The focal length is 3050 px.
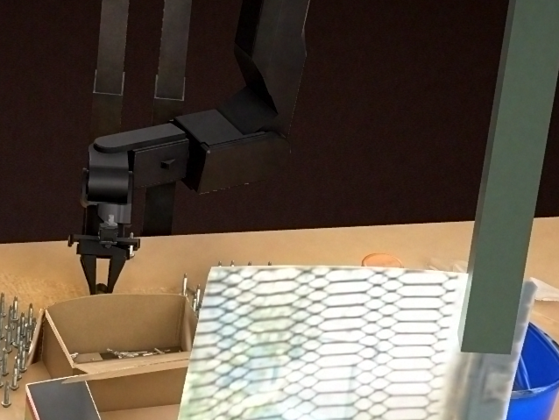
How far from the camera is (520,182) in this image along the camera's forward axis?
3.49m

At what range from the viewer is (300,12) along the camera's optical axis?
14.728ft

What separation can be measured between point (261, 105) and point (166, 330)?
440 mm

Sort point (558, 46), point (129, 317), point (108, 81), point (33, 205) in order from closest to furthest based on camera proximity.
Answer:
point (558, 46), point (129, 317), point (108, 81), point (33, 205)

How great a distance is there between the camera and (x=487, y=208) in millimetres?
3506

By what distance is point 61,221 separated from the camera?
19.765 ft

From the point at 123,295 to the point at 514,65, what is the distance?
1063mm

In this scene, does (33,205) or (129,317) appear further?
(33,205)

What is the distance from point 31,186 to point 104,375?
2194 mm

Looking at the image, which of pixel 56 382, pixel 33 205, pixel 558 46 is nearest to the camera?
pixel 558 46

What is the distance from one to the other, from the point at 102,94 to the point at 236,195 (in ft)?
5.01

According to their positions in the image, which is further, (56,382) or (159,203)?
(159,203)

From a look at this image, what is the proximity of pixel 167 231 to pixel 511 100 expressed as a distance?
1.44 metres

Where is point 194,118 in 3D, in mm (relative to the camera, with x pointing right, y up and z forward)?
(-128, 137, 4571)

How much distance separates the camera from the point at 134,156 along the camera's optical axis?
14.697ft

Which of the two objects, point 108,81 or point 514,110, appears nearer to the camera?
point 514,110

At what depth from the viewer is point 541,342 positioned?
14.124 feet

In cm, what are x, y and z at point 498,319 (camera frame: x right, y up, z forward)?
(25.8, -12.9, 358.7)

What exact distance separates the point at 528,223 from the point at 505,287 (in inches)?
3.55

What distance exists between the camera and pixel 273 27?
4478 mm

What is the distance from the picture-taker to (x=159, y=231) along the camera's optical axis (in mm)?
4793

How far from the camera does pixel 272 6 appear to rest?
14.630 feet

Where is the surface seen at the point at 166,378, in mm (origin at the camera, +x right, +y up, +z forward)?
(-156, -233, 4214)
